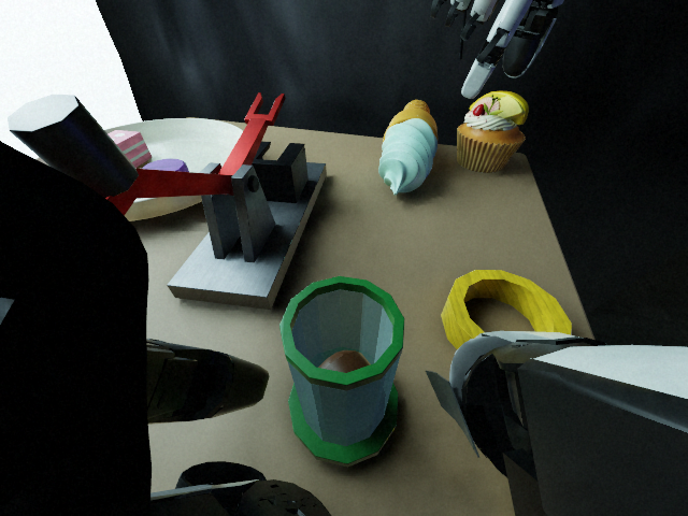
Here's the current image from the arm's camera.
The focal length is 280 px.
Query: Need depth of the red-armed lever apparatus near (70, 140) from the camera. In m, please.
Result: 0.077 meters
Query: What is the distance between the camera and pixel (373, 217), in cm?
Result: 24.7 centimeters
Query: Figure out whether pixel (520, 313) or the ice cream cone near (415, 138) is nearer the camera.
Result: pixel (520, 313)
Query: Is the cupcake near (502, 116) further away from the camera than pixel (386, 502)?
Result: yes
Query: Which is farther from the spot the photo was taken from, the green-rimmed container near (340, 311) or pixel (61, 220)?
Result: the green-rimmed container near (340, 311)
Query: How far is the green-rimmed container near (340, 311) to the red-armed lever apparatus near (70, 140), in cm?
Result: 9.8 centimeters
